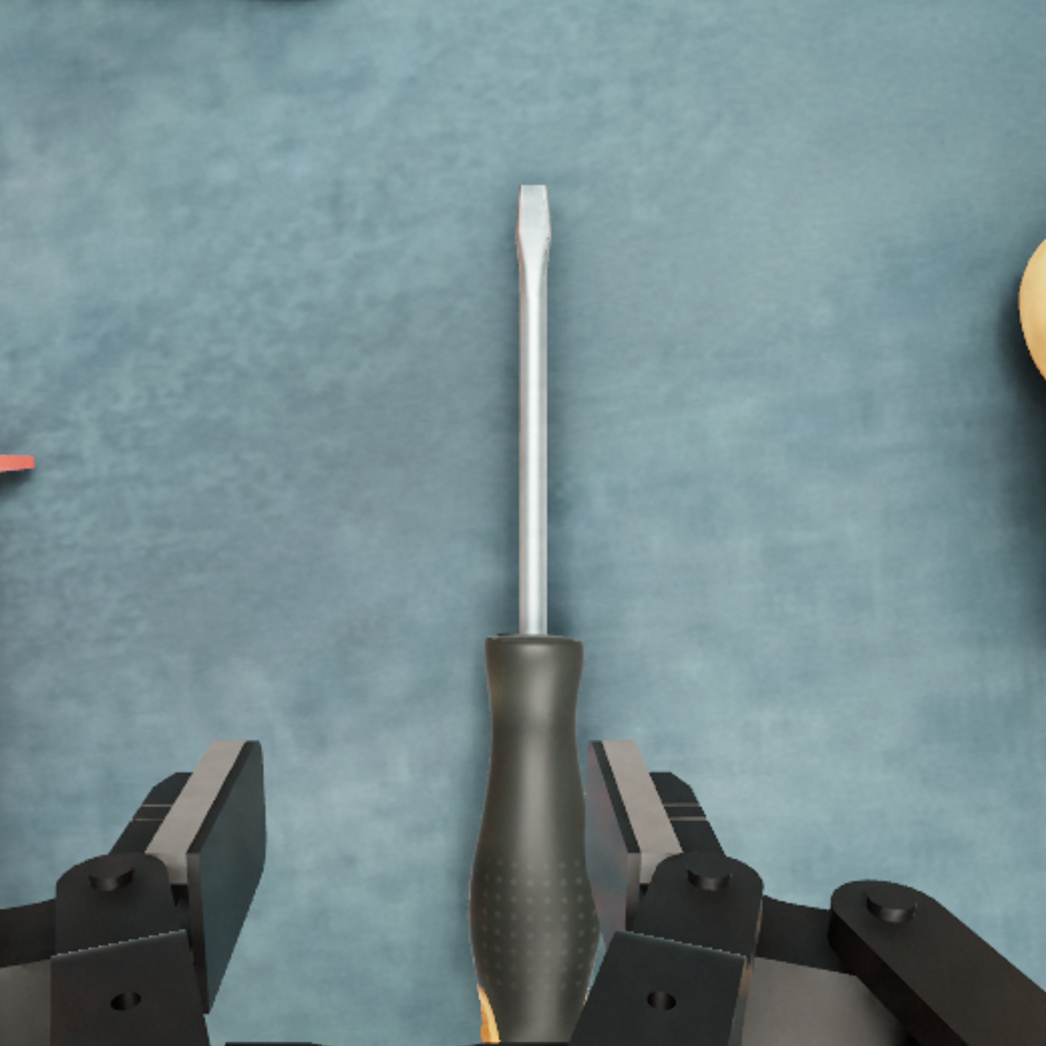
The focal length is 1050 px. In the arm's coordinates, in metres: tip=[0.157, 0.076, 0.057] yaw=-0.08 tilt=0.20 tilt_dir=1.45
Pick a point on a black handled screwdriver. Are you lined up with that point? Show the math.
Black handled screwdriver: pixel (521, 918)
Spot straight below the gripper: (434, 707)
Error right in the picture ≈ 0.019 m
Error up in the picture ≈ -0.040 m
Picture right, in the arm's axes = (cos(yaw), sin(yaw)) = (cos(-0.08), sin(-0.08)) = (0.997, -0.080)
Picture up, in the arm's axes = (-sin(yaw), cos(yaw)) = (0.080, 0.997)
Move = error right × picture right + error up × picture up = 0.019 × (0.997, -0.080) + (-0.040) × (0.080, 0.997) = (0.016, -0.041) m
Target = tip + move = (0.157, 0.076) + (0.016, -0.041) = (0.173, 0.035) m
Distance to move = √(0.016² + (-0.041)²) = 0.044 m
Lined up (within 0.02 m)? 0.044 ≥ 0.02, so no
